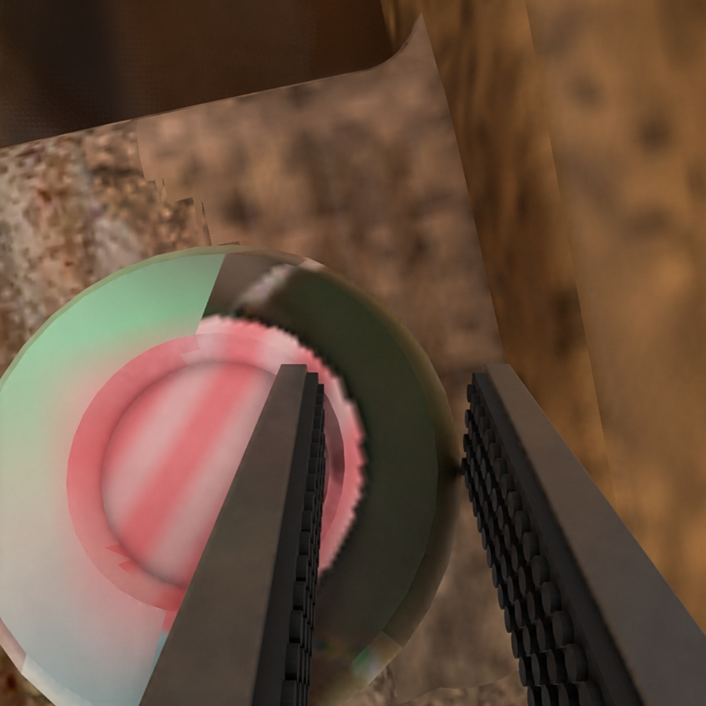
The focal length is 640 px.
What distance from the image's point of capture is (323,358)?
0.382ft

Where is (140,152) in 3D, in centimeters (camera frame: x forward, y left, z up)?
(19.7, 6.5, 6.2)

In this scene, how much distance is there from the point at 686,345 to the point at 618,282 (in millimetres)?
22

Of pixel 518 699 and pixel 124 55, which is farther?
pixel 124 55

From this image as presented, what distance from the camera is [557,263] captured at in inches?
5.99

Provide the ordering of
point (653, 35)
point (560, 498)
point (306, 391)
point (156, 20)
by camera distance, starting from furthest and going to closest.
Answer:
point (156, 20) > point (653, 35) > point (306, 391) > point (560, 498)

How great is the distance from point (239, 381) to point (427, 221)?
10.1 centimetres

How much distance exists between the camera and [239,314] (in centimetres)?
11.9

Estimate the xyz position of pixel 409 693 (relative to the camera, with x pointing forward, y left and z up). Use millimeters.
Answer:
(199, -18, -105)

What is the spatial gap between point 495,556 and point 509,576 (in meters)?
0.011

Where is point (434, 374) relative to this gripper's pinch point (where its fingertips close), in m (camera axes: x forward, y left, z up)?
(0.009, -0.008, 0.009)

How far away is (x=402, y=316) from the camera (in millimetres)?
197

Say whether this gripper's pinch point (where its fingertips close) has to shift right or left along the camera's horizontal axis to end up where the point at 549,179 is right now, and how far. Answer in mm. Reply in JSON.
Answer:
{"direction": "right", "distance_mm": 38}

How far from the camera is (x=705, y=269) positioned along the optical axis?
0.489 feet

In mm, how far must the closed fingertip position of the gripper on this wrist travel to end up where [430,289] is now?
96

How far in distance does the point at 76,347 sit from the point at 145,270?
19 millimetres

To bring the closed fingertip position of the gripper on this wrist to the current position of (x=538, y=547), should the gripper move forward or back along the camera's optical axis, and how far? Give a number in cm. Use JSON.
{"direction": "back", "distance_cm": 4.2}

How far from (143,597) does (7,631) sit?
0.87 inches

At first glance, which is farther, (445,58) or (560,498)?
(445,58)

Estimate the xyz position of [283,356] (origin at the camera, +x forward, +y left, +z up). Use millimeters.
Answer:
(118, 13, -1)

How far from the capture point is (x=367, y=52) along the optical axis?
0.807ft

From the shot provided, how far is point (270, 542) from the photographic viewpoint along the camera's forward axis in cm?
6.6

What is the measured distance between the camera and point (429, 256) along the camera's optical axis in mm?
201

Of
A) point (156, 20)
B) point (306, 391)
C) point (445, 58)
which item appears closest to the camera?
point (306, 391)

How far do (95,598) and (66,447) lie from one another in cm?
2.6

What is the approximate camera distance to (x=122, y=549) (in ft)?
0.374

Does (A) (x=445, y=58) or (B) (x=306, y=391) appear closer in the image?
(B) (x=306, y=391)
